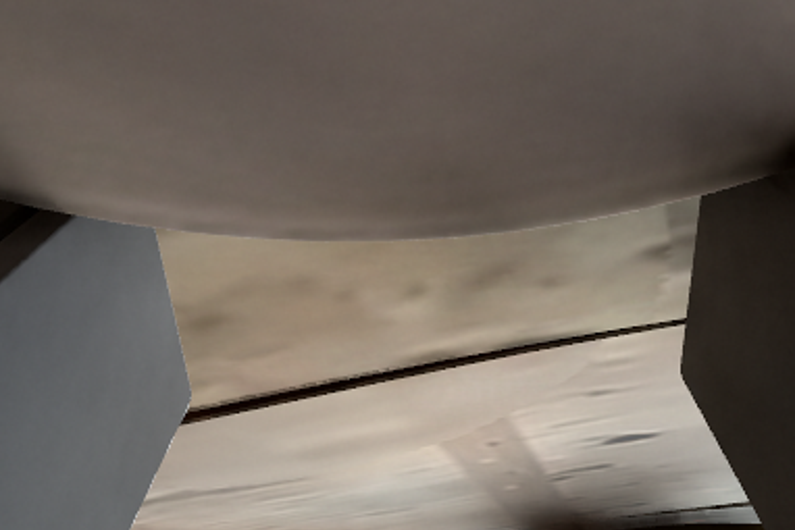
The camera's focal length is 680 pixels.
**Question:** Vertical misalignment, gripper frame, to the surface at <596, 427>: how much and which way? Report lengths in centimeters.
**Answer:** 7.0cm down in the wrist view.

**Question:** need to line the fingers up with the surface at <177, 233>, which way, left or right?
**Answer:** I'd say left.

**Question:** How far is the surface at <177, 233> beyond where the jaws currently end, along the gripper axis? Report lengths in centimeters.
**Answer:** About 2.2cm.

**Question:** What direction, left or right, puts the gripper in line with the surface at <596, 427>?
**Answer:** Right, judging by the image.

**Question:** Robot, how far forward along the approach axis is the surface at <596, 427> from your fingertips? Report lengths in centimeters.
**Answer:** 5.7cm in the pointing direction.

